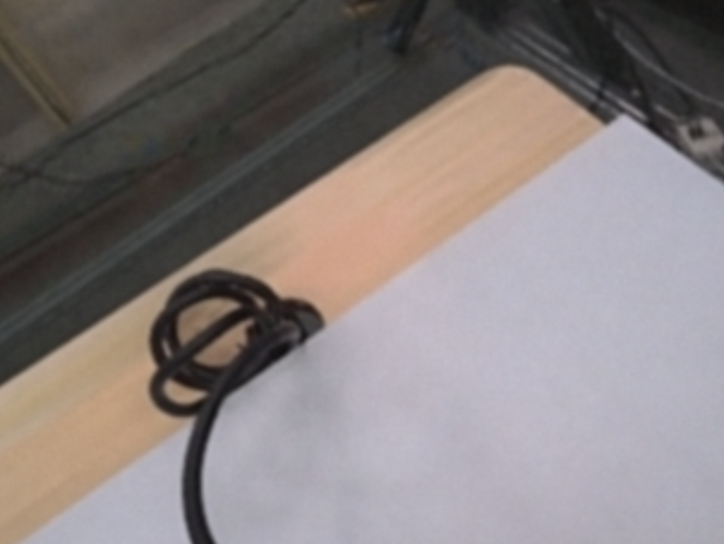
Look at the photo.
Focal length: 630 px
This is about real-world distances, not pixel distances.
The distance separating the spot at (209, 540) and the spot at (231, 315) is roughly 10.3 centimetres.
Between the spot at (269, 355) and the spot at (192, 463), the one closer to the camera is the spot at (192, 463).
Between the spot at (209, 540) and the spot at (262, 360), the one that comes first in depth is the spot at (209, 540).
The 3D distance between the spot at (195, 300) and the spot at (286, 312) comes to 6.2 centimetres.
Between the spot at (231, 315) and the spot at (286, 312), the object deeper in the scene is the spot at (286, 312).
The range from the camera to the spot at (195, 300) is 31.9 centimetres.
The distance from the spot at (192, 463) to the spot at (262, 360) is 10.8 centimetres.
